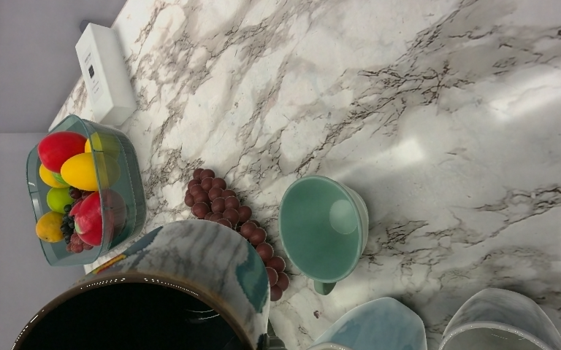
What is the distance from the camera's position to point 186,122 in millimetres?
474

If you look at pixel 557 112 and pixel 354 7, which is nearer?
pixel 557 112

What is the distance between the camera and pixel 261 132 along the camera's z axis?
1.266ft

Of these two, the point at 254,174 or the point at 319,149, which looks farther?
the point at 254,174

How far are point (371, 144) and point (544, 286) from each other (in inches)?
6.79

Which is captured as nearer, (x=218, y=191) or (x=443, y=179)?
(x=443, y=179)

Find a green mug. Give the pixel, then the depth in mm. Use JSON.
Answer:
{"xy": [340, 222], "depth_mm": 324}

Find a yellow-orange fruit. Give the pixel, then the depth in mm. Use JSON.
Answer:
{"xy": [47, 224], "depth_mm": 656}

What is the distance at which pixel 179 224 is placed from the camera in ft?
0.408

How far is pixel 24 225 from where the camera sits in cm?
76.5

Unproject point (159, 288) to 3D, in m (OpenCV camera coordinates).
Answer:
(-0.057, 0.054, 0.147)

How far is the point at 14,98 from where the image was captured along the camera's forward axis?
69.2 cm

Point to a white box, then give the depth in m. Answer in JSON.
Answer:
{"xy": [104, 57], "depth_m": 0.536}

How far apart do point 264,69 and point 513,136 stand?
25.8 centimetres

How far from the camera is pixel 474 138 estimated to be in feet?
0.825

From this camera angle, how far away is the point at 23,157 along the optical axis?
81.2cm

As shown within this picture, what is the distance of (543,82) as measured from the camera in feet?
0.731

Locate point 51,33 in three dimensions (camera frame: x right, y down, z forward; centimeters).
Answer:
(-41.8, -25.8, 56.7)

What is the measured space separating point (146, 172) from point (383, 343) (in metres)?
0.475

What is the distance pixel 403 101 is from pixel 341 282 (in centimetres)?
19.8
